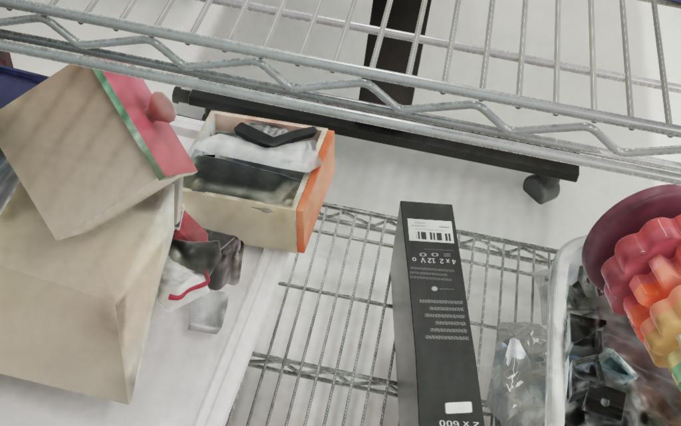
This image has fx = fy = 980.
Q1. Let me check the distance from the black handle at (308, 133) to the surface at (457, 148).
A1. distance from the black handle at (308, 133) to the surface at (457, 148) is roughly 21.2 inches

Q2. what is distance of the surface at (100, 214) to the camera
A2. The distance from the camera to the surface at (100, 214) is 29.3 inches.

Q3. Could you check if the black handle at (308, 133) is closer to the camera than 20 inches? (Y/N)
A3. N

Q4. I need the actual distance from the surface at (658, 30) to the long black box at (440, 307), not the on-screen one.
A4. The actual distance between the surface at (658, 30) and the long black box at (440, 307) is close to 20.0 inches.

